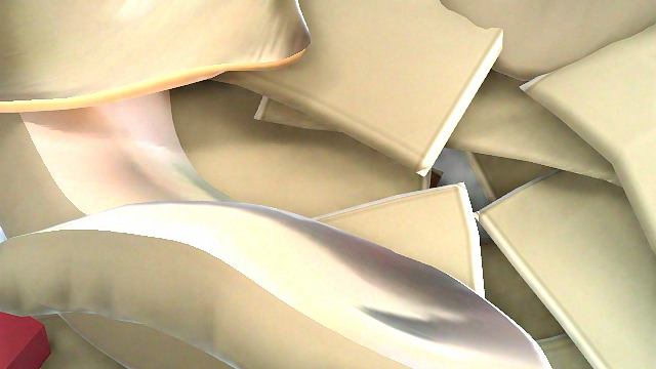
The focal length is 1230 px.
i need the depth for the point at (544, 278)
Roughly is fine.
about 0.86 m
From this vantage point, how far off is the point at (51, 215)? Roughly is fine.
about 0.86 m
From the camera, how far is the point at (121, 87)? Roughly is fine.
about 0.89 m
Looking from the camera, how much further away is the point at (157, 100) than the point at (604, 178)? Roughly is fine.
about 0.14 m
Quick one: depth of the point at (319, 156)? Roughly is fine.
about 0.97 m
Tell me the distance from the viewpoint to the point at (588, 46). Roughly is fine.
about 0.90 m
